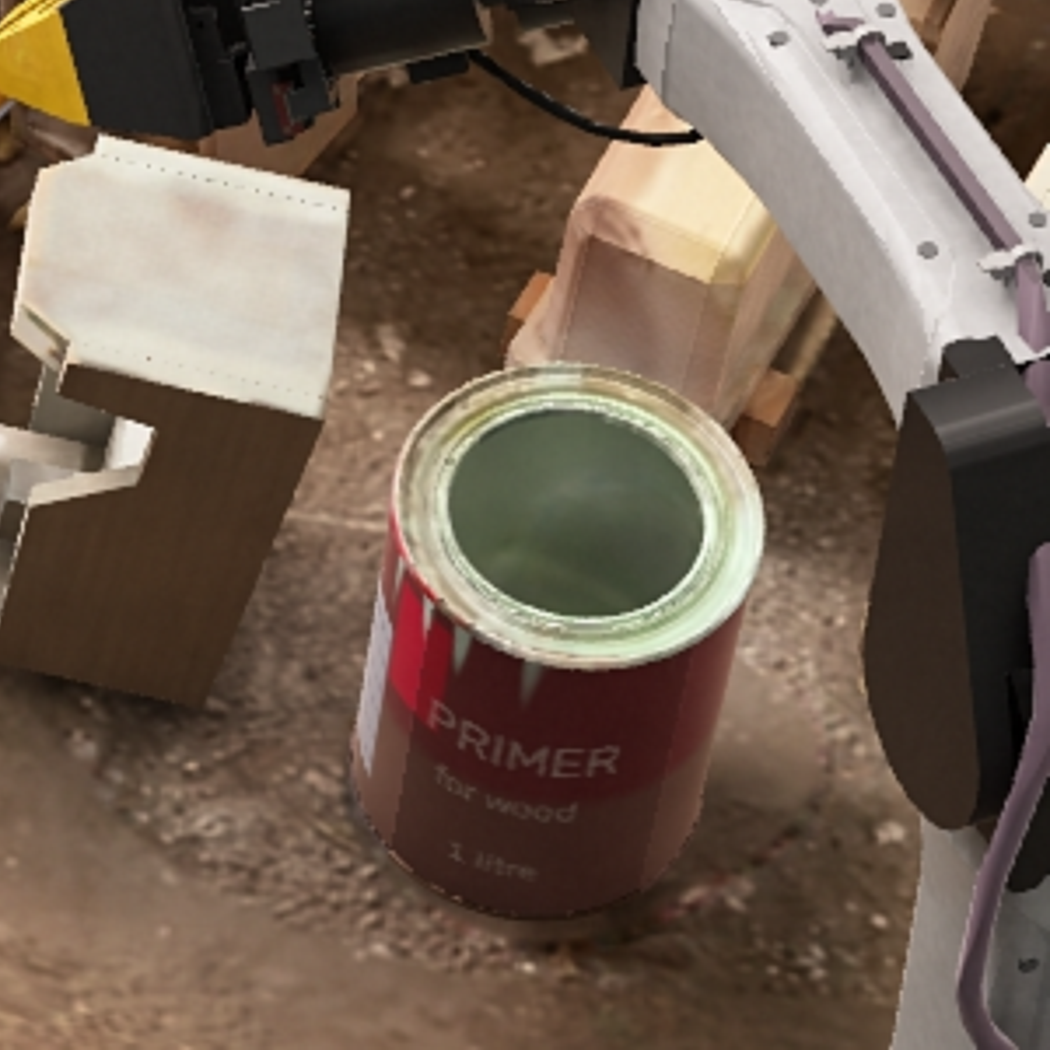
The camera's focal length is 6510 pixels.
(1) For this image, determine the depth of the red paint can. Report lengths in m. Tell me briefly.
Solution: Estimated at 2.03 m.
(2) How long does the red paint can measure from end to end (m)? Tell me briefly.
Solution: 0.19 m end to end.
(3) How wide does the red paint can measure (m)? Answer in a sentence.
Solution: I'd say 0.11 m.
